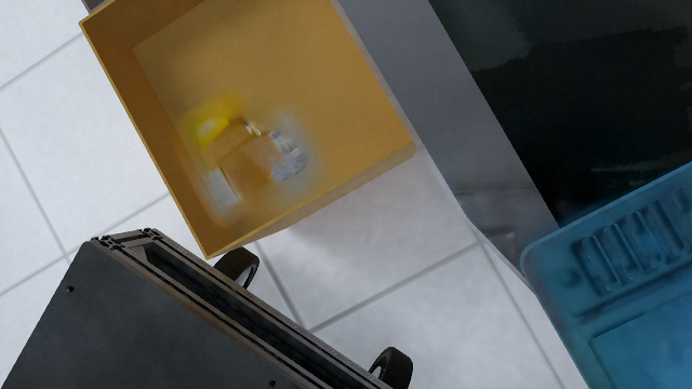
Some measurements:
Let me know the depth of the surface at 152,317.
Depth: 0.468 m.
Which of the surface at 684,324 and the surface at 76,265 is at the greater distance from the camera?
The surface at 76,265 is deeper.
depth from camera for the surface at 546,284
The camera is 0.116 m from the surface at 546,284.
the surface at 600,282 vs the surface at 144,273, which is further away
My answer is the surface at 144,273.
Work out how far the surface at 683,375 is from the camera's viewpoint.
Maybe 0.115 m.
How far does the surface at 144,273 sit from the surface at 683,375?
Estimated: 0.489 m.
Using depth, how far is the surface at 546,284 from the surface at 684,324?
Estimated: 0.038 m.
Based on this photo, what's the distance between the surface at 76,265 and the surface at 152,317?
I get 0.108 m.
